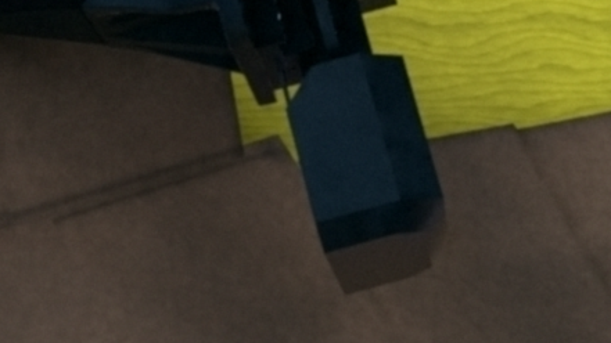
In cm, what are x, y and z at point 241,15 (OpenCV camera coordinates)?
(-1.4, -3.4, 33.8)

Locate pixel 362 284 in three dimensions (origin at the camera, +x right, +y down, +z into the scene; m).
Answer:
(0.013, 0.026, 0.367)

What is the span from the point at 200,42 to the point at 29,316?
0.256 feet

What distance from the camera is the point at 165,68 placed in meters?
0.42

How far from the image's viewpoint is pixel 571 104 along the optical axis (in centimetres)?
50.2

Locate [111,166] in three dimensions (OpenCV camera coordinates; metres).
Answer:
(-0.050, -0.001, 0.410)

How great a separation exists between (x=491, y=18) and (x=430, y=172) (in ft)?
0.63

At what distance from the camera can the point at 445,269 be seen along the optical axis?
43.7 cm

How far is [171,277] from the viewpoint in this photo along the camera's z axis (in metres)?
0.40

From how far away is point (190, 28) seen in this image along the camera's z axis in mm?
381

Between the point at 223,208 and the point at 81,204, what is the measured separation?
3.9cm

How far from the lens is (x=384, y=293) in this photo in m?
0.42

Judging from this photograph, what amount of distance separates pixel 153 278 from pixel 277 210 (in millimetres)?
44

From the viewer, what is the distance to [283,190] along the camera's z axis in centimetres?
43.2

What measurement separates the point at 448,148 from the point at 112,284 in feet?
0.39

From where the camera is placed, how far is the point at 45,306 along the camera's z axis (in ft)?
1.27

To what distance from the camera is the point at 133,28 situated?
0.38 meters
